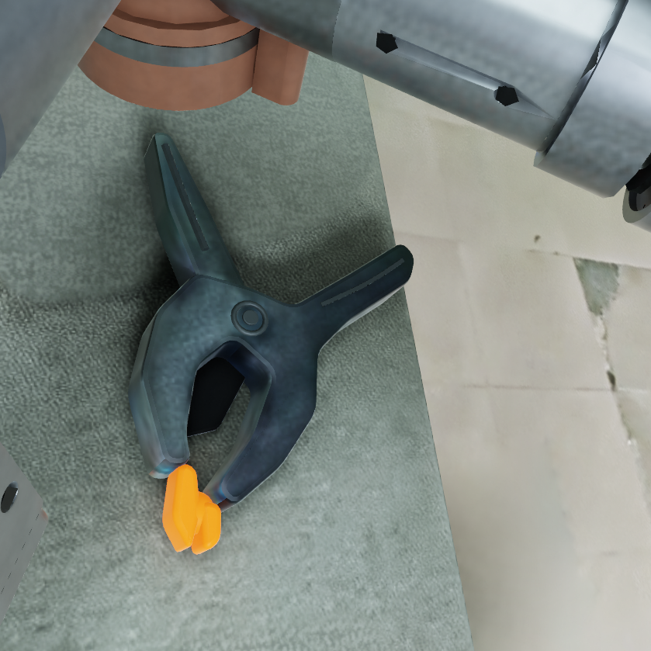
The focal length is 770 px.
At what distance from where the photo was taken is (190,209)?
11.44 inches

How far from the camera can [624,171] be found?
16.0 centimetres

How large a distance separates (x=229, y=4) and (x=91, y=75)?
50mm

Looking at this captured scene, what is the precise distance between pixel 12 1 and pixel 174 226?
210 mm

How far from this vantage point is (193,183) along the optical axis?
29.9cm

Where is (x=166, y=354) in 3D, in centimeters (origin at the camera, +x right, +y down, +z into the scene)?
(-5.4, 1.0, 26.4)

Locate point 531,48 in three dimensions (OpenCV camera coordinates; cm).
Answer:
(4.2, -5.6, 15.3)

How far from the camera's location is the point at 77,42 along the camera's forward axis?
0.096 meters

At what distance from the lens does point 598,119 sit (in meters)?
0.154

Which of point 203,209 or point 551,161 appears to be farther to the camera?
point 203,209

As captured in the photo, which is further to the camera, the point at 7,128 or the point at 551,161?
the point at 551,161

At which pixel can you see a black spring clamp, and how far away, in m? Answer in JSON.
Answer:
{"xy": [224, 349], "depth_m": 0.284}

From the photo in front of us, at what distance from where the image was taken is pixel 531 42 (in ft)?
0.502

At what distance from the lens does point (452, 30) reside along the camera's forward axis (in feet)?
0.512

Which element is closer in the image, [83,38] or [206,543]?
[83,38]

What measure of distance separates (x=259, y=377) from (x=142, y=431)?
46mm

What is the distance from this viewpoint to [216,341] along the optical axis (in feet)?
0.899

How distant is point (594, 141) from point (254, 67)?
0.097 metres
